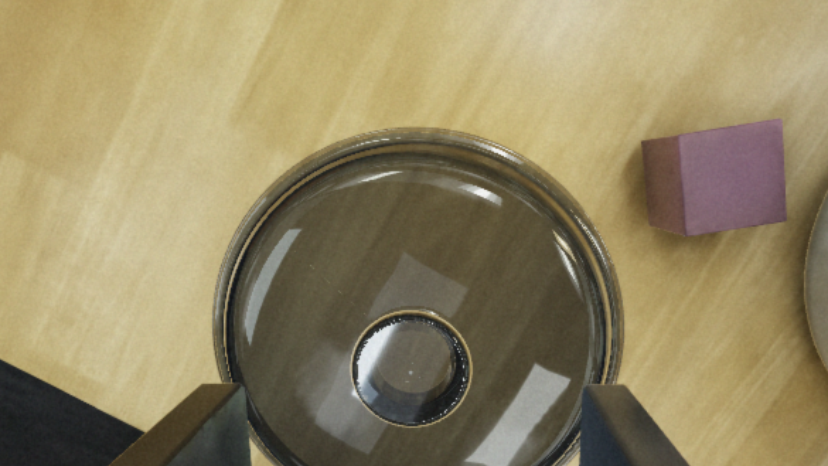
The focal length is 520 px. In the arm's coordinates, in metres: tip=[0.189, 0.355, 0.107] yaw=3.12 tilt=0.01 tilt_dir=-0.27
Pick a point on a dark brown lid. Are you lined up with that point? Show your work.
Dark brown lid: at (459, 285)
Spot straight below the gripper: (425, 360)
Offset right in the picture ≈ 0.009 m
Offset up in the picture ≈ 0.017 m
Picture right, in the arm's axes = (cos(yaw), sin(yaw)) = (cos(3.12), sin(3.12)) = (-1.000, 0.022)
Picture up, in the arm's axes = (-sin(yaw), cos(yaw)) = (-0.022, -1.000)
Move = offset right × picture right + offset up × picture up = 0.009 × (-1.000, 0.022) + 0.017 × (-0.022, -1.000) = (-0.009, -0.017) m
Goal = tip + move = (0.189, 0.355) + (-0.009, -0.017) = (0.180, 0.338) m
Length of the move = √((-0.009)² + (-0.017)²) = 0.019 m
Lined up (within 0.02 m)? 0.019 < 0.02, so yes
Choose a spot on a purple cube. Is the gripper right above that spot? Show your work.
Purple cube: at (743, 184)
Spot straight below the gripper: (425, 360)
Offset right in the picture ≈ 0.078 m
Offset up in the picture ≈ 0.045 m
Picture right, in the arm's axes = (cos(yaw), sin(yaw)) = (cos(3.12), sin(3.12)) = (-1.000, 0.022)
Picture up, in the arm's axes = (-sin(yaw), cos(yaw)) = (-0.022, -1.000)
Move = offset right × picture right + offset up × picture up = 0.078 × (-1.000, 0.022) + 0.045 × (-0.022, -1.000) = (-0.079, -0.043) m
Goal = tip + move = (0.189, 0.355) + (-0.079, -0.043) = (0.110, 0.312) m
Length of the move = √((-0.079)² + (-0.043)²) = 0.090 m
Lined up (within 0.02 m)? 0.090 ≥ 0.02, so no
